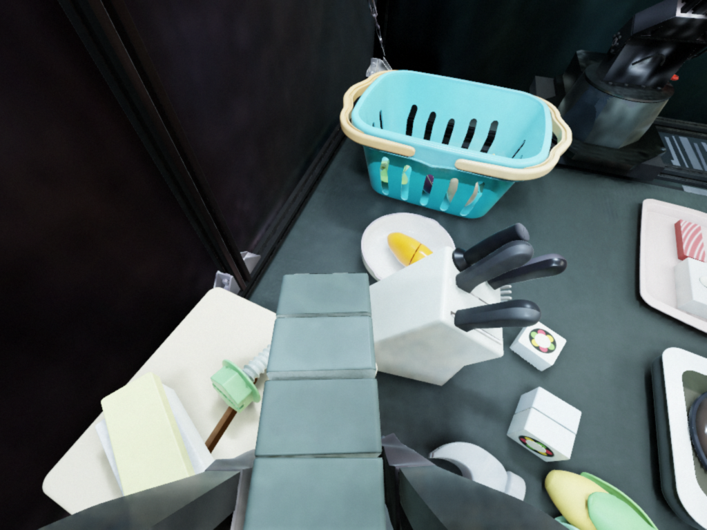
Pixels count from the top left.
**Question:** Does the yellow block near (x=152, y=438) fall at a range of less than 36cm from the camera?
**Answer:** Yep

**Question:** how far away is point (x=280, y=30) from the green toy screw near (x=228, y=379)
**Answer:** About 35.2cm

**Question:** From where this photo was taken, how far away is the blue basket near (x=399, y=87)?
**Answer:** About 46.8cm

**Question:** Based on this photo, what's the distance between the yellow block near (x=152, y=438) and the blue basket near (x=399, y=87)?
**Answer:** About 51.0cm

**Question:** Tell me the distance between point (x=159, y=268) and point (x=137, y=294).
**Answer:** About 2.6cm

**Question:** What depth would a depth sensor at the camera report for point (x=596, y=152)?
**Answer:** About 48.1cm

